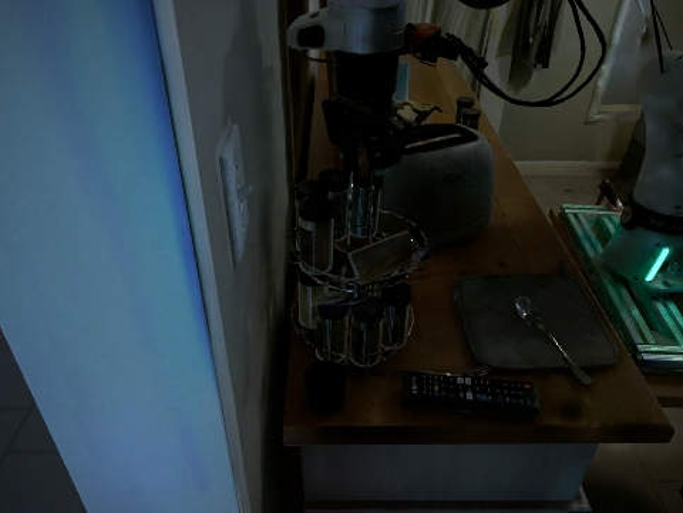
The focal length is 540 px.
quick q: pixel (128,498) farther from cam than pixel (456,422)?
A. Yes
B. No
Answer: B. No
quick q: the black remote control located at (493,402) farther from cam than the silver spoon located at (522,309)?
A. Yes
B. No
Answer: B. No
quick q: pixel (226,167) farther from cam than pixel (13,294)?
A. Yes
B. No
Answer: A. Yes
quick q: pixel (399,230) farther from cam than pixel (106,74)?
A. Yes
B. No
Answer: A. Yes
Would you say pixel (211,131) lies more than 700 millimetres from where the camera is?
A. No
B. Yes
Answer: A. No
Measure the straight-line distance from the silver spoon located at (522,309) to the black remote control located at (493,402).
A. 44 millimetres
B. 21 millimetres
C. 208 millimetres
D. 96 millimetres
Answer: C. 208 millimetres
